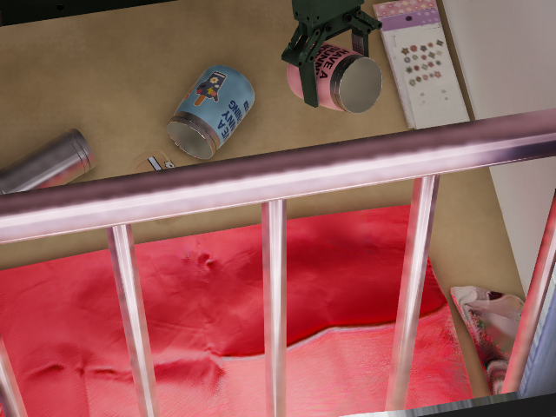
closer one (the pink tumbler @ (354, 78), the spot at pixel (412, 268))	The spot at pixel (412, 268)
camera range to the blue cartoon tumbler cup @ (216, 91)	2.4 m
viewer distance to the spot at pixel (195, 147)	2.5 m
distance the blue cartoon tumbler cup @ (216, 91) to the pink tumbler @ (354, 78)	0.2 m
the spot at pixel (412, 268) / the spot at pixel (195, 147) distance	0.9 m
